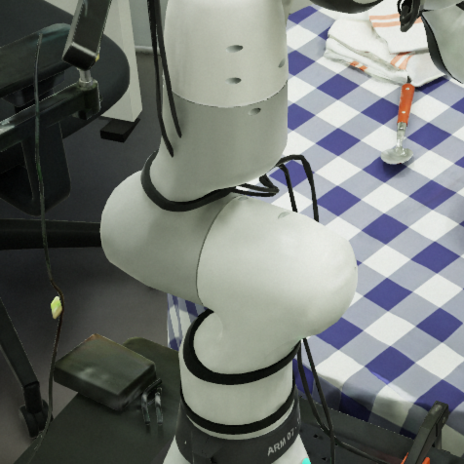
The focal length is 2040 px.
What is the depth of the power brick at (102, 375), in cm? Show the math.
Actual size ~ 7.2 cm
Endpoints: (91, 398), (119, 344)
Size in pixels = sqrt((119 - 91)**2 + (398 - 344)**2) = 61 px
Distance = focal length * actual size / size in pixels = 2040 * 7.2 / 61 = 240.8 cm
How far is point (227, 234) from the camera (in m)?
1.840
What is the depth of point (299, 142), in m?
2.651
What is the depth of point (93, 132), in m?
3.919
